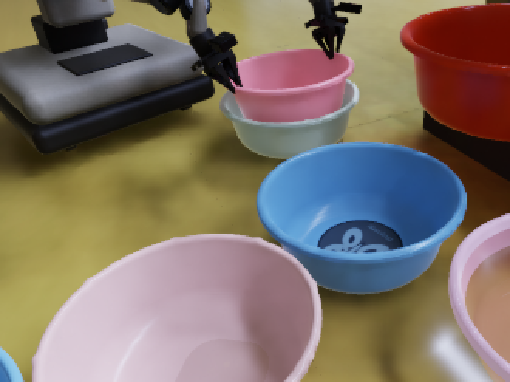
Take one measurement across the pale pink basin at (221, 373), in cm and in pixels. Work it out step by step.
Actual size ≈ 33.4 cm
Opposite edges: (35, 354), (315, 354)
Size in pixels = 315 − 35 = 280 px
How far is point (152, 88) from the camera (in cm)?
129.3
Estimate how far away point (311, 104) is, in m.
1.103
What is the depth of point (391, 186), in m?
0.978
